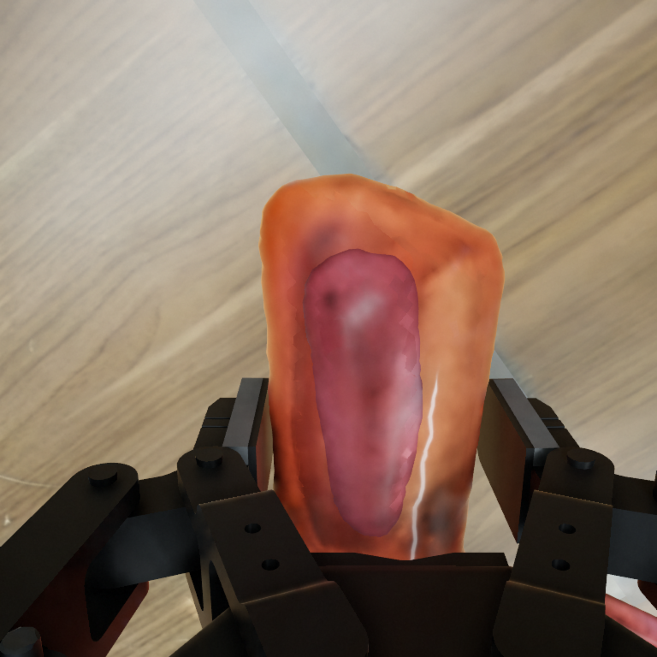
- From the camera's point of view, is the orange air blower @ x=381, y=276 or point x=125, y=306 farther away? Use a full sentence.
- Of the two, point x=125, y=306 and the orange air blower @ x=381, y=276, the farther is point x=125, y=306.
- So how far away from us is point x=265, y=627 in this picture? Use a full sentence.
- Point x=265, y=627 appears at a camera distance of 88 mm.
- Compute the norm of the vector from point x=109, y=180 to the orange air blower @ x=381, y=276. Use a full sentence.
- The segment joining point x=109, y=180 and the orange air blower @ x=381, y=276 has a length of 225 mm.
